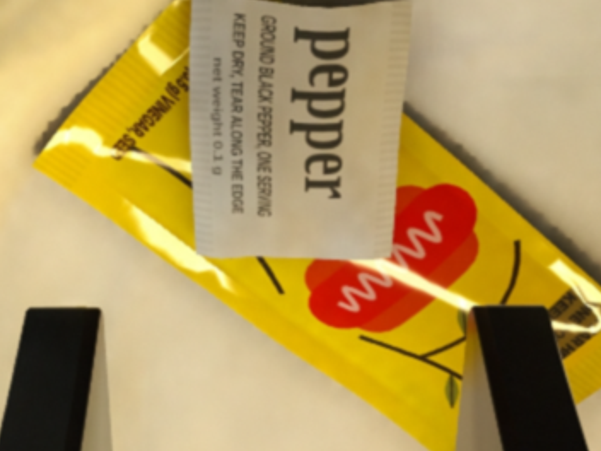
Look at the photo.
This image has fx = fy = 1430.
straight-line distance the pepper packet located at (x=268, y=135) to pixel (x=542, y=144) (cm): 3.4
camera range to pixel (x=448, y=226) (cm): 17.6
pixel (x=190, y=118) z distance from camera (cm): 16.4
